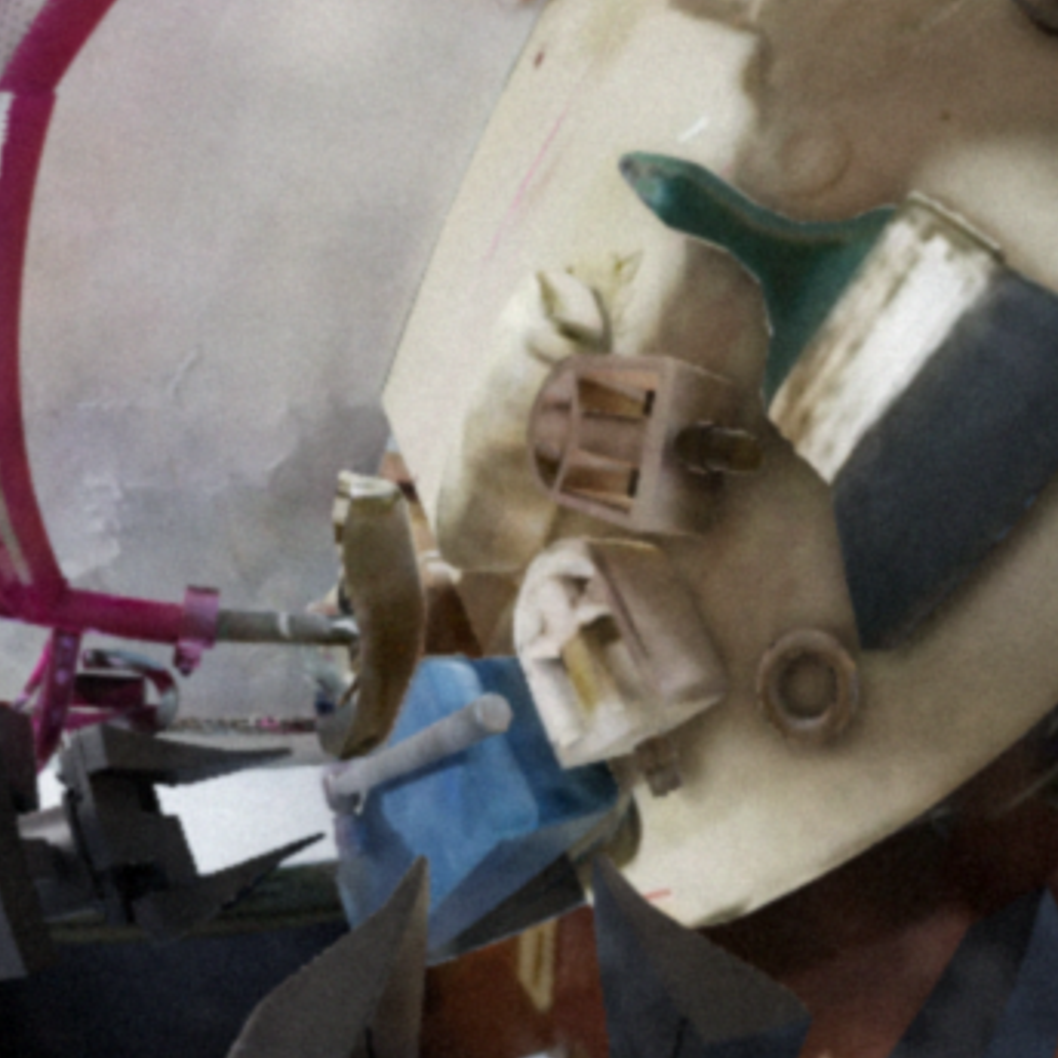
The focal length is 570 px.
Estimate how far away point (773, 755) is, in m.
0.165
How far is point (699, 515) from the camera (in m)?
0.186
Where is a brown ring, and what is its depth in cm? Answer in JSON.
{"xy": [813, 730], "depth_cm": 14.8}
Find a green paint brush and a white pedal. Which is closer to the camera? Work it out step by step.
Green paint brush: pixel (875, 318), depth ≈ 11.8 cm
White pedal: pixel (622, 665), depth ≈ 19.7 cm
Comparison: 11.8 < 19.7
Closer to the camera: green paint brush
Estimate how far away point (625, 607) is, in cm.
18.2
